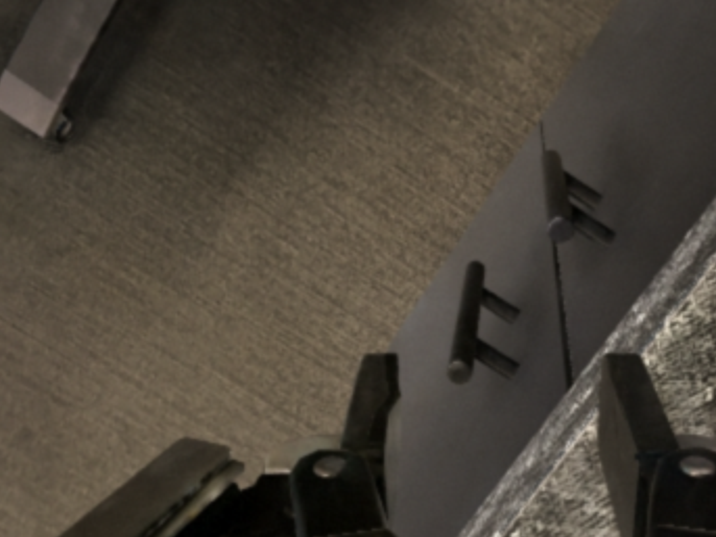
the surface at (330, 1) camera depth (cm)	111.1
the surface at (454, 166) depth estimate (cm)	114.2
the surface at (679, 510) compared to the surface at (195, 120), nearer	surface at (679, 510)
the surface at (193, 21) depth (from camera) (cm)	114.6
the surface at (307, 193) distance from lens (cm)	118.3
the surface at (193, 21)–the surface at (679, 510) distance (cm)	109.5
